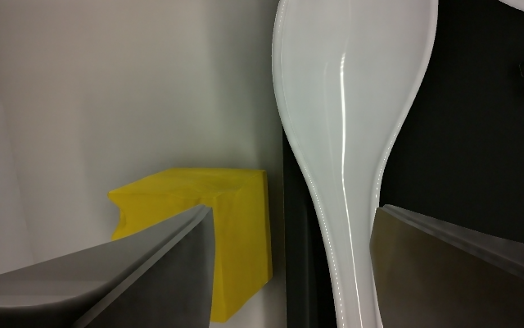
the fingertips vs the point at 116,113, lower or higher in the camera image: Lower.
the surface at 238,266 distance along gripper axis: 0.03 m.
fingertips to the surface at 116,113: 0.11 m.
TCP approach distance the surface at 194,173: 0.06 m.
